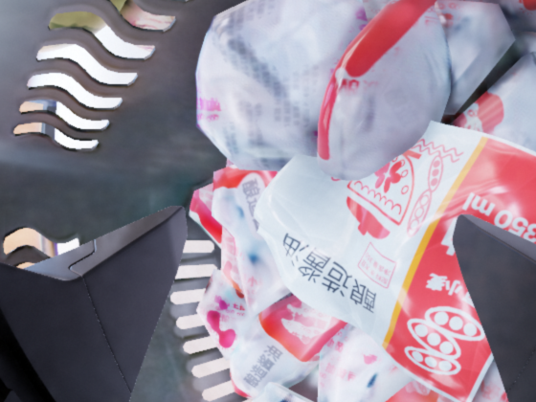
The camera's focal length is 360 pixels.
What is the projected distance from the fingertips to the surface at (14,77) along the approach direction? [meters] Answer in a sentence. For the fingertips to be even with the surface at (14,77), the arm must advance 0.064m.
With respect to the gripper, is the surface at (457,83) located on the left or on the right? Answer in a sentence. The side of the gripper that the surface at (457,83) is on is the right.
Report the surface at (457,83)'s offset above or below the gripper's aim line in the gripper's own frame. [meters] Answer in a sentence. In the gripper's own frame, the vertical correction needed to align with the surface at (457,83) is 0.038m up.
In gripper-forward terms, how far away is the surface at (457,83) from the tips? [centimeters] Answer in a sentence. The fingertips would come level with the surface at (457,83) after a forward move of 6.9cm.
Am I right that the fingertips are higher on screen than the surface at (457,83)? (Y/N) N.
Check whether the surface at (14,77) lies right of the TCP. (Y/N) N.
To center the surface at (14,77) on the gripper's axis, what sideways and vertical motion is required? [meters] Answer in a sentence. Aligning the claw with the surface at (14,77) in the gripper's own frame takes 0.164m left and 0.052m up.
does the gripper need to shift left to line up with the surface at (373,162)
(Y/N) N.
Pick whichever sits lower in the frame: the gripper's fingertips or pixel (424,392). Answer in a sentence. Pixel (424,392) is lower in the frame.
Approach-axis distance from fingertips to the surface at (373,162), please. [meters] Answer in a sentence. Along the tool axis, the surface at (373,162) sits beyond the tool tip by 0.050m.
